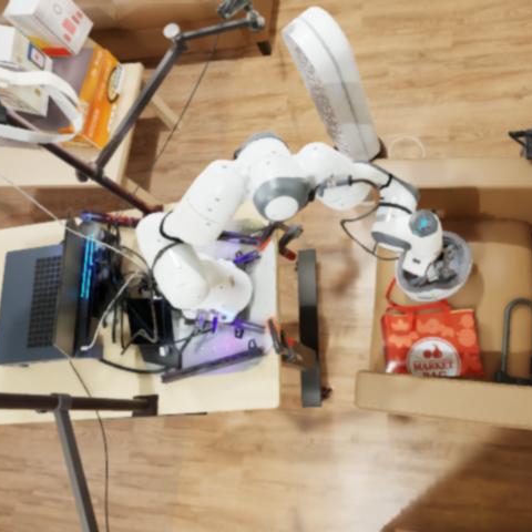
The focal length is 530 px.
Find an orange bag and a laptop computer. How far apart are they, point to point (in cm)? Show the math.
Orange bag: pixel (423, 355), depth: about 164.4 cm
Laptop computer: pixel (59, 328), depth: about 133.6 cm
Gap in the image plane: about 99.2 cm
Depth gap = 164.4 - 133.6 = 30.8 cm
Total distance = sqrt(gap in the image plane^2 + depth gap^2) = sqrt(99.2^2 + 30.8^2) = 103.9 cm
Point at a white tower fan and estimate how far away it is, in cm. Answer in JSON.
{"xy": [326, 65], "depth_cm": 142.5}
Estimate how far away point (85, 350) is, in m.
1.572
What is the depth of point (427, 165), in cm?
159.1
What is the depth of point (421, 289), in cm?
156.2
